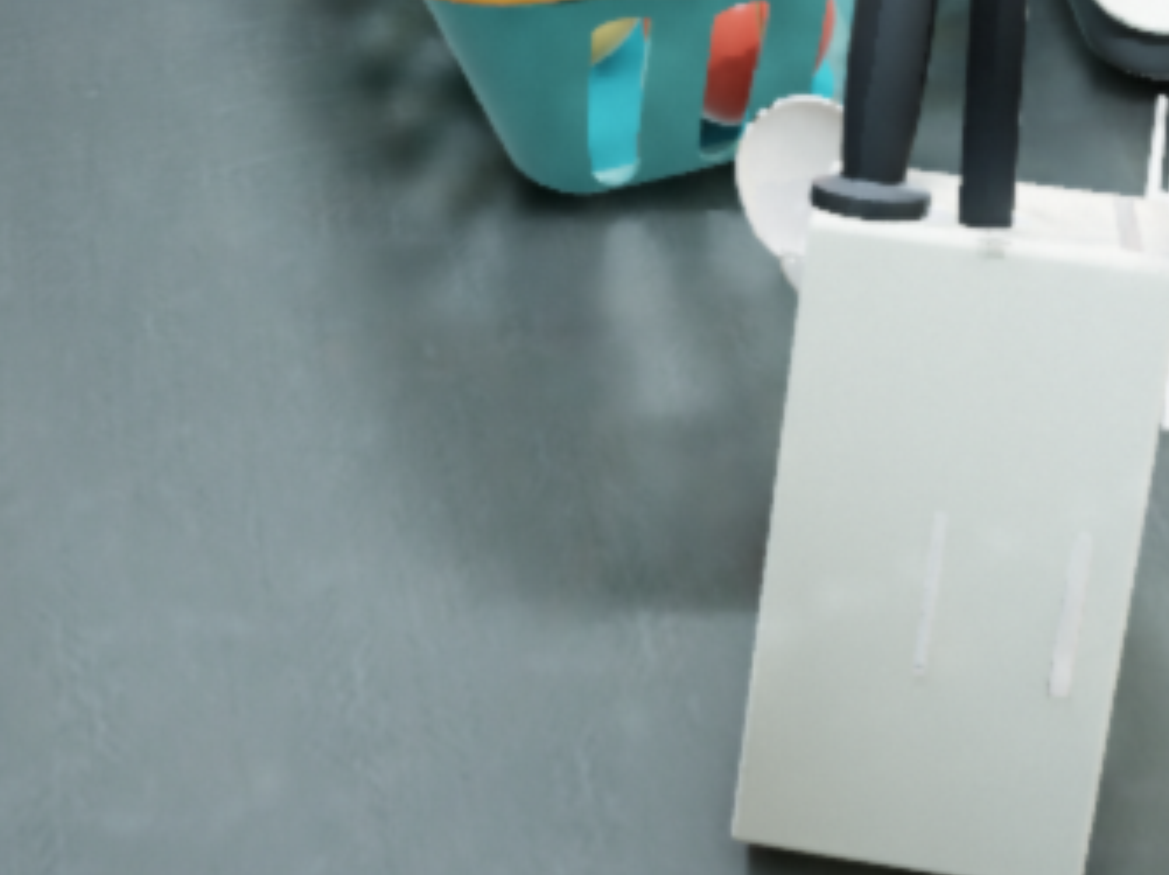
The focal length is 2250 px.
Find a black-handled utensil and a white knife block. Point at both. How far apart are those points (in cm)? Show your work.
Black-handled utensil: pixel (887, 117), depth: about 42.5 cm
White knife block: pixel (995, 341), depth: about 43.0 cm
Offset across the image: about 4.7 cm
Depth offset = 43.0 - 42.5 = 0.5 cm
Total distance = sqrt(offset across the image^2 + depth offset^2) = sqrt(4.7^2 + 0.5^2) = 4.7 cm
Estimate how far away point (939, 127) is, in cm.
63.0
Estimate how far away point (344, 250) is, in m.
0.61
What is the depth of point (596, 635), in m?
0.54
